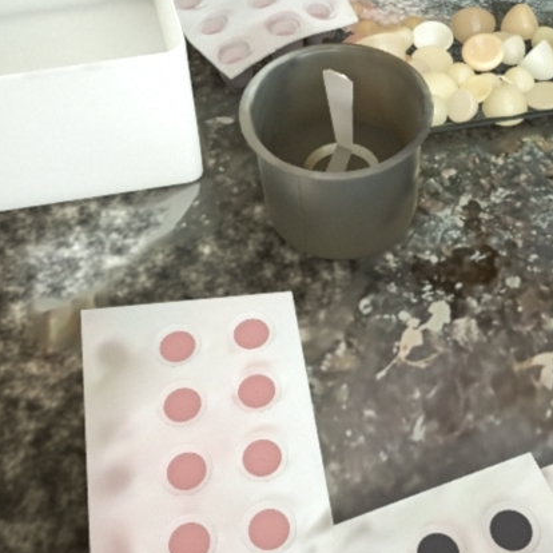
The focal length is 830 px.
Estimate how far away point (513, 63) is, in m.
0.936
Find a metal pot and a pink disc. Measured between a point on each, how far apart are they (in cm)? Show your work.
Metal pot: pixel (334, 206), depth ≈ 73.2 cm
Pink disc: pixel (206, 470), depth ≈ 64.5 cm
Gap across the image ≈ 23.3 cm
Depth gap = 73.2 - 64.5 = 8.7 cm
Straight-line distance = √(gap across the image² + depth gap²) = √(23.3² + 8.7²) = 24.9 cm
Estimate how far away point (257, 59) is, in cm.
90.5
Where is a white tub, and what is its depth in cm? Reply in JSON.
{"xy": [46, 55], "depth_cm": 98.5}
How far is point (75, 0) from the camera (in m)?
1.031
